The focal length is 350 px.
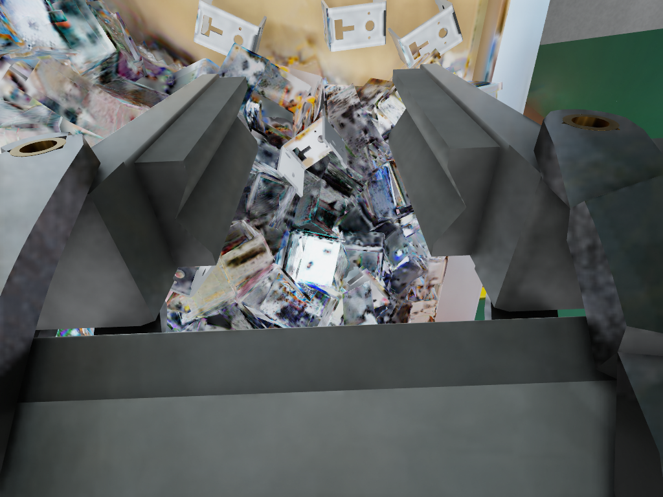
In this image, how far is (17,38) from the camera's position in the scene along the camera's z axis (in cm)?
16.6

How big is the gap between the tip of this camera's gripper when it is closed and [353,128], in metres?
0.127

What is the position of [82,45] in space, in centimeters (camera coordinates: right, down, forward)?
(-12.2, -10.0, 17.4)

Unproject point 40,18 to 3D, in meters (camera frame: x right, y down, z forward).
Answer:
(-0.135, -0.107, 0.165)

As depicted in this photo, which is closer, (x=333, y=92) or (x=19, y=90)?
(x=19, y=90)

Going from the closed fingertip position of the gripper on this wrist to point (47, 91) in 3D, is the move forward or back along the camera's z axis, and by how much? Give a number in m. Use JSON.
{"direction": "forward", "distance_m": 0.064}

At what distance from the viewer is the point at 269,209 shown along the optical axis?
0.240m

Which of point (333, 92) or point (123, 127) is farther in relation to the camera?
point (333, 92)

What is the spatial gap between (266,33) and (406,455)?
0.260m

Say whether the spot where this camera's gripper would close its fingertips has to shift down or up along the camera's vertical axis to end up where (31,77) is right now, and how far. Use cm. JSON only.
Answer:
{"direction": "up", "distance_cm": 4.1}

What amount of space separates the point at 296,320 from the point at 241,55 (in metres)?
0.169

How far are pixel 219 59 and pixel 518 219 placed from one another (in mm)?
246

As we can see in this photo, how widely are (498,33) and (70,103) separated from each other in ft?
0.767

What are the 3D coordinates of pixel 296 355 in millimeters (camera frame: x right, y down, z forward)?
(-2, 7, 24)

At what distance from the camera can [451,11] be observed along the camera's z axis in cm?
20.1

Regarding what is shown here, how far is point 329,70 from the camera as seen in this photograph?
245mm

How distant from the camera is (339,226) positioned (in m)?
0.283

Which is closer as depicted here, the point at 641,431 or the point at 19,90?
the point at 641,431

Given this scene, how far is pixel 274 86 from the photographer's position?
21.6 centimetres

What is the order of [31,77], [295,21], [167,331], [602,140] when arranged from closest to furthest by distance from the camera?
[602,140], [31,77], [295,21], [167,331]

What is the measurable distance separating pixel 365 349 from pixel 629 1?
742 millimetres

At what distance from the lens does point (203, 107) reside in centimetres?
7.5

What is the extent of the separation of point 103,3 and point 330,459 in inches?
11.21

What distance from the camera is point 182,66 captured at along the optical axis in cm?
23.9

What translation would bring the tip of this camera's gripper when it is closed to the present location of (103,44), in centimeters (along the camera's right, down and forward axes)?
(-11.1, -6.2, 7.3)

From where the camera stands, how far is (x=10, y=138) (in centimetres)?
15.6

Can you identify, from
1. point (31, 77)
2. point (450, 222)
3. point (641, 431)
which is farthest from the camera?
point (31, 77)
